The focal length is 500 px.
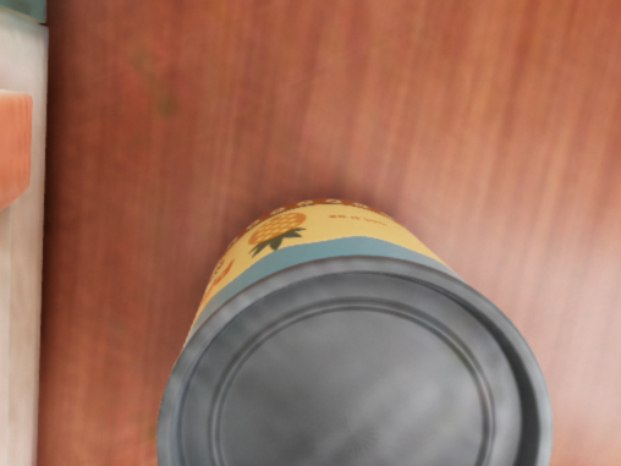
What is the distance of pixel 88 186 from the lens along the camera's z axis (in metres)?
0.125

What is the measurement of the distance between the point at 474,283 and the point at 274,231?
6.3 cm

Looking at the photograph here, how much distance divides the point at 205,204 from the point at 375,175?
45 millimetres

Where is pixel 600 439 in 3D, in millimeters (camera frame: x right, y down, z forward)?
(83, 59, 153)

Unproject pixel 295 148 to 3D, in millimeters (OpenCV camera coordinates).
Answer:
(-4, -22, 127)

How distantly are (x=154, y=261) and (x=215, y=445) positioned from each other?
0.194 feet

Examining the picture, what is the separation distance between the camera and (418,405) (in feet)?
0.287

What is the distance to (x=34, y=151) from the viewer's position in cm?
11.1

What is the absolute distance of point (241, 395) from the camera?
0.085m

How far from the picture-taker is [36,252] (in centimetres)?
11.9

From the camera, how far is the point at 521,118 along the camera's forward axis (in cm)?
12.9

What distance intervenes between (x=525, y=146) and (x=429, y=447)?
80mm

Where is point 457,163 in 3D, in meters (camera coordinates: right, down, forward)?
(0.038, -0.018, 0.131)

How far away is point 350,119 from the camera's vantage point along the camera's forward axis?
0.413 feet

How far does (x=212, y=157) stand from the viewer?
0.413 feet

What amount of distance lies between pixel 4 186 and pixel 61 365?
0.078 m

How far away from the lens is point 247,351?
0.082 m

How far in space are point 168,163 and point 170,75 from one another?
2.2cm
